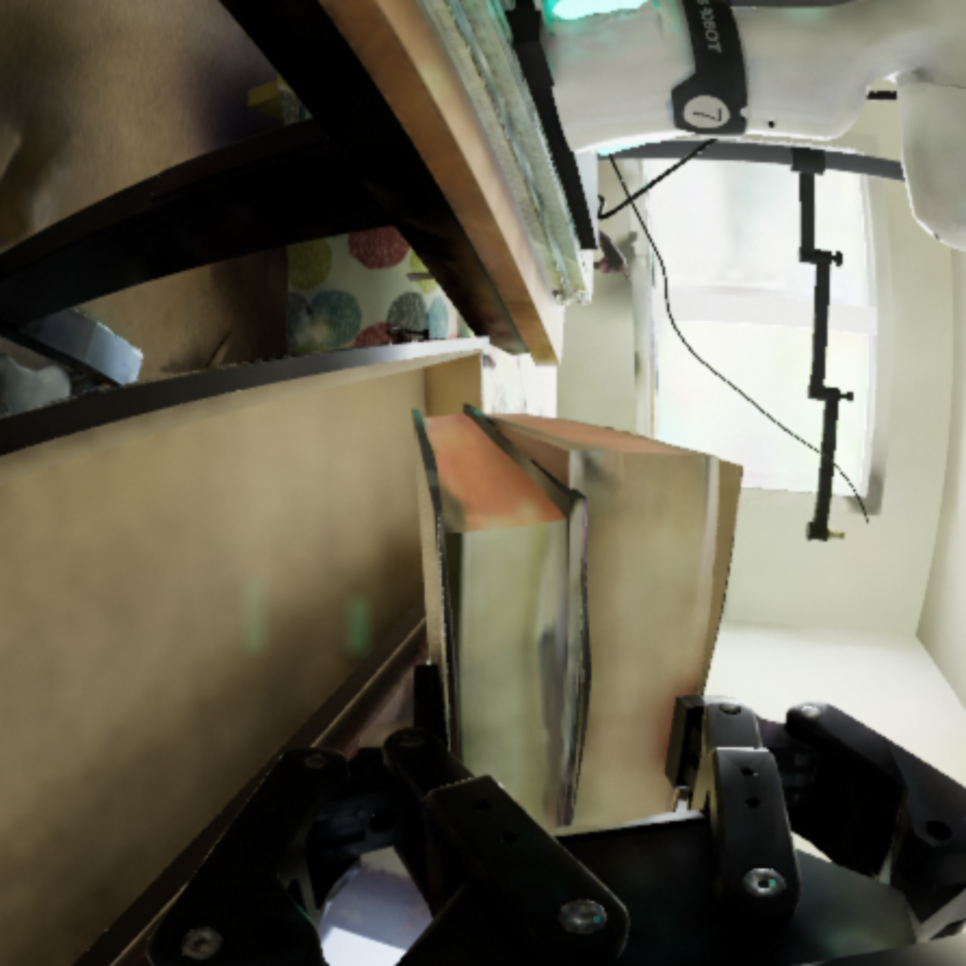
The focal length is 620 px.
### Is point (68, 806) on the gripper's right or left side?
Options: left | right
left

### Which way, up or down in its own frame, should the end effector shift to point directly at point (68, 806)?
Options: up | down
down

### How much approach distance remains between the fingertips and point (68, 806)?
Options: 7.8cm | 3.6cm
7.8cm

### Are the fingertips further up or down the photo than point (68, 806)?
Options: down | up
up

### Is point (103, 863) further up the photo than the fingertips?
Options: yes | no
no

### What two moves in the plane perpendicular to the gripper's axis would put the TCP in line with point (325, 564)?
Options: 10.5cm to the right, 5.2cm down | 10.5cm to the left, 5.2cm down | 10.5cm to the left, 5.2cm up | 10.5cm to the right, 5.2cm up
10.5cm to the left, 5.2cm down

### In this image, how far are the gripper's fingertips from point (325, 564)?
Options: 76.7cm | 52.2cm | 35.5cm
35.5cm

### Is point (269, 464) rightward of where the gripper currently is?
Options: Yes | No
No

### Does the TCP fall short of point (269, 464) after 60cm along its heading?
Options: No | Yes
No

